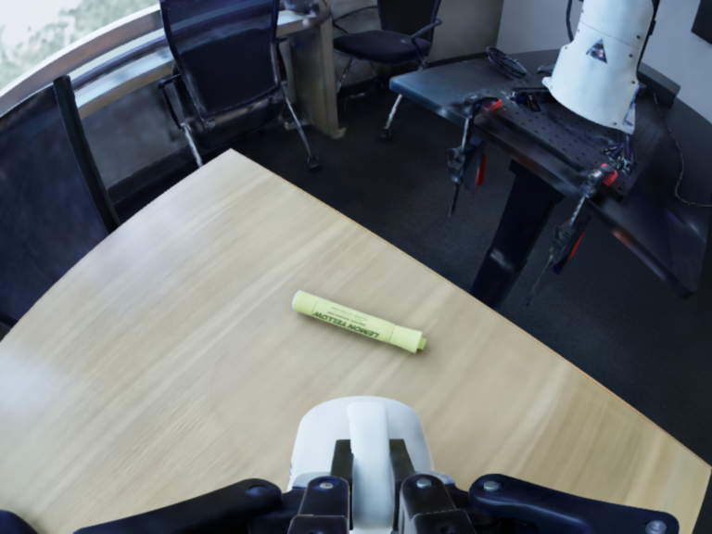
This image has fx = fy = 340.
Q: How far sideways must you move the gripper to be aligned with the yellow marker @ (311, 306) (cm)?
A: left: 4.3
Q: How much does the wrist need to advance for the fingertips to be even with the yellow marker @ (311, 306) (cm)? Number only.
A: 15.9
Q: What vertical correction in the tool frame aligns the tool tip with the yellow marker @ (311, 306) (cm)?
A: up: 6.6
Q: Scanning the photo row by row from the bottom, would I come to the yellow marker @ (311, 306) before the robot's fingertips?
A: no
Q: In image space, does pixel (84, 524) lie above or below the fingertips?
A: below
